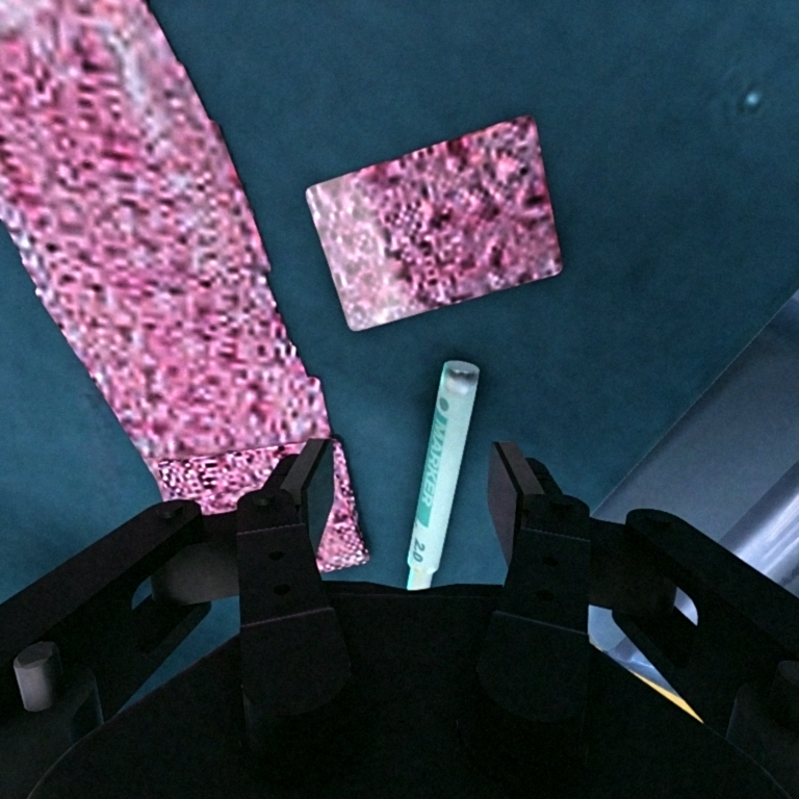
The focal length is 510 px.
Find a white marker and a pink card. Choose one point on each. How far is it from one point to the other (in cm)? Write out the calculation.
White marker: at (449, 438), depth ≈ 21.4 cm
Pink card: at (415, 237), depth ≈ 19.6 cm
Difference in the image plane ≈ 8.0 cm
Depth difference = 21.4 - 19.6 = 1.8 cm
Total distance = sqrt(difference in the image plane^2 + depth difference^2) = sqrt(8.0^2 + 1.8^2) = 8.2 cm
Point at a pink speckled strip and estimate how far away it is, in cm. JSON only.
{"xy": [161, 255], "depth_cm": 20.2}
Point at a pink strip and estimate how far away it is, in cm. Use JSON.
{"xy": [233, 400], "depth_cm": 22.5}
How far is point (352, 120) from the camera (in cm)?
18.4
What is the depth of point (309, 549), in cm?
8.5
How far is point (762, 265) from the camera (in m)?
0.198
